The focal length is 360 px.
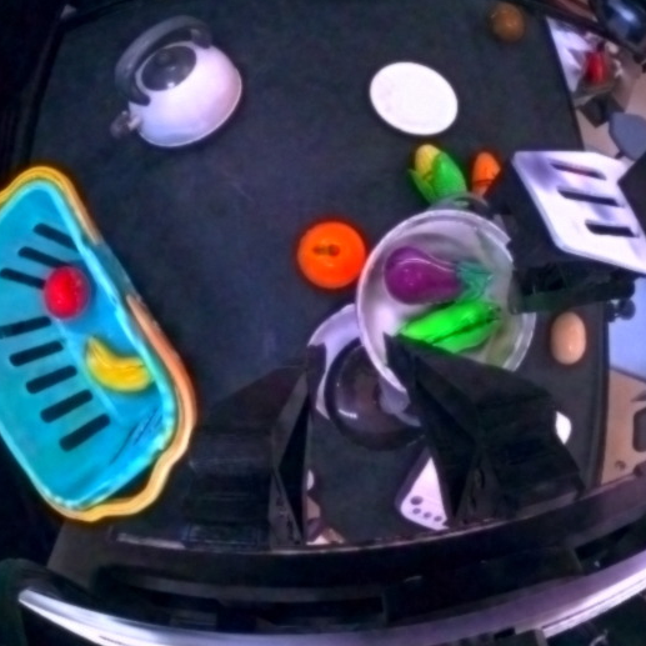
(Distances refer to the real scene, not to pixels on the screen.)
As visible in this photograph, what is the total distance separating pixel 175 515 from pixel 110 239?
31.4 centimetres

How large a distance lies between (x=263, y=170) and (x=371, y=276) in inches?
7.03

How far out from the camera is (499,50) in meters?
0.336

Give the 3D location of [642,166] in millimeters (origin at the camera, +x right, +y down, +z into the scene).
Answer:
(128, -65, 92)

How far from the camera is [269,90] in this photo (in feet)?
1.084

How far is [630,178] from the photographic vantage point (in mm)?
100

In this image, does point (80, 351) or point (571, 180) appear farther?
point (80, 351)

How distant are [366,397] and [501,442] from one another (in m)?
0.236

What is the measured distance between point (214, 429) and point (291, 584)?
0.037 metres

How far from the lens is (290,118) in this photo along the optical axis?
1.093 feet

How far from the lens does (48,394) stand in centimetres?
27.4

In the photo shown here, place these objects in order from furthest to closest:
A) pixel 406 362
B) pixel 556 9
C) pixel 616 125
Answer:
pixel 616 125 > pixel 556 9 > pixel 406 362

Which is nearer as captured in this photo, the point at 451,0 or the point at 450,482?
the point at 450,482

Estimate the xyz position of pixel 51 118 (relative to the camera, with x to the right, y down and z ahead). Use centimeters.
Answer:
(-36.3, -26.5, 32.0)

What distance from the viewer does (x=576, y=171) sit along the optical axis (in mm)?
307

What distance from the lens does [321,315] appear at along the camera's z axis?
0.343 metres

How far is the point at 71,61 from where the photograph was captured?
1.036 ft

